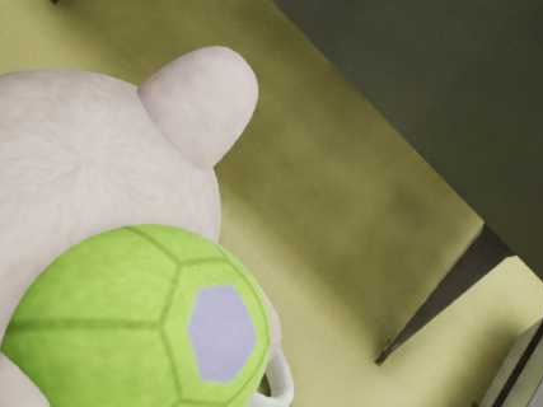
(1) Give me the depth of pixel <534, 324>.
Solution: ~96.7 centimeters
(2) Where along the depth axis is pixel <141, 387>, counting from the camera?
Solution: ~68.9 centimeters
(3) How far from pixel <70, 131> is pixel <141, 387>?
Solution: ~10.5 centimeters
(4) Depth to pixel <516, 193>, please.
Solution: ~80.1 centimeters
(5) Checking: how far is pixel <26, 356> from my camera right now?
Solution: ~67.9 centimeters
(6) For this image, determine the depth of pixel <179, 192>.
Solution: ~74.2 centimeters
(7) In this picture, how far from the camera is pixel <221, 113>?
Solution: ~75.2 centimeters
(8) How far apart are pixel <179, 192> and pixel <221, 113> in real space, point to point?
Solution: ~3.9 centimeters
